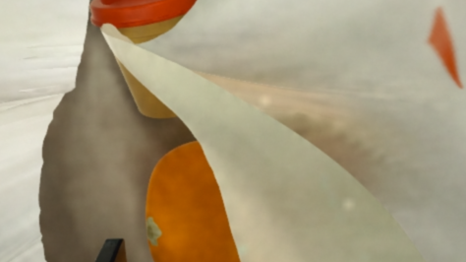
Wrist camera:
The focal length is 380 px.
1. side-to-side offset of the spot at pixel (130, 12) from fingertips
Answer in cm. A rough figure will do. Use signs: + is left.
4
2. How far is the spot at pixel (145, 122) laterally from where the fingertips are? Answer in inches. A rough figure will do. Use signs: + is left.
2
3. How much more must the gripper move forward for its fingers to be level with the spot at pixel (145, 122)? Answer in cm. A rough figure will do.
6
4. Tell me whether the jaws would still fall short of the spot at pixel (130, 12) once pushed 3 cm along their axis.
No
